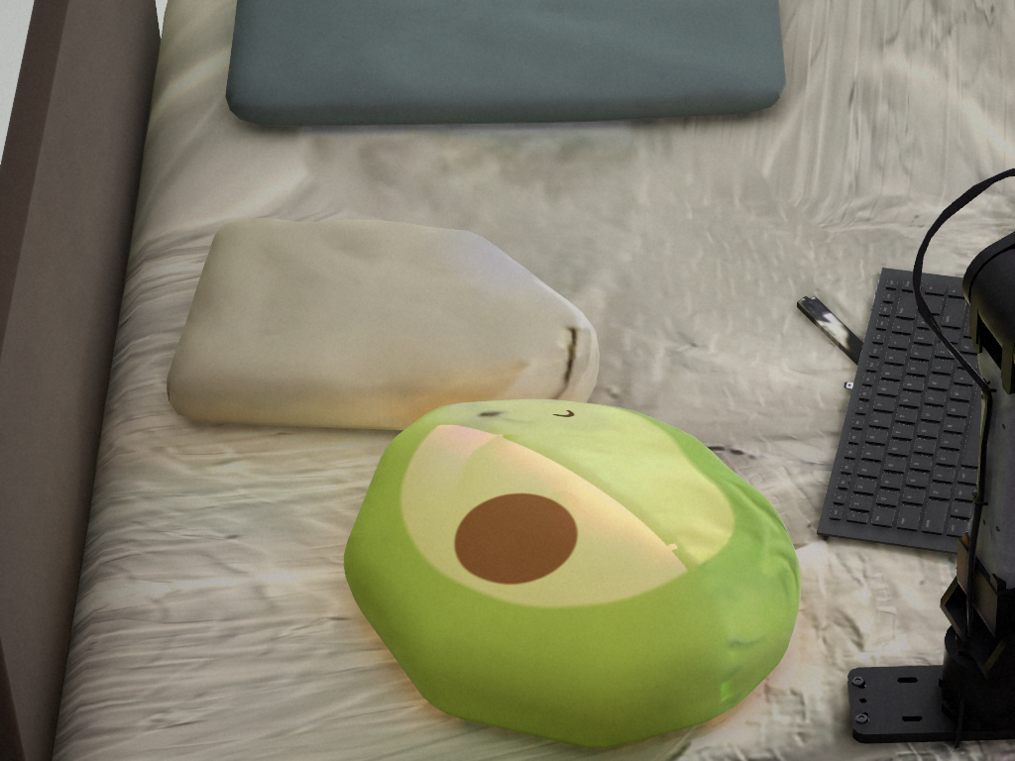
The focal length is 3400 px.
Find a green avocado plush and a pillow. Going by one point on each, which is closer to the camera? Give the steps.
Green avocado plush: pixel (472, 538), depth ≈ 257.6 cm
Pillow: pixel (359, 302), depth ≈ 283.9 cm
Compare the depths: 257.6 < 283.9
Closer: green avocado plush
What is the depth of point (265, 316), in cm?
284.3
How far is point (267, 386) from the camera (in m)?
2.801
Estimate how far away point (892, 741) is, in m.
2.530
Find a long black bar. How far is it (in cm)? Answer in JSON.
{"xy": [852, 350], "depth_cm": 287.0}
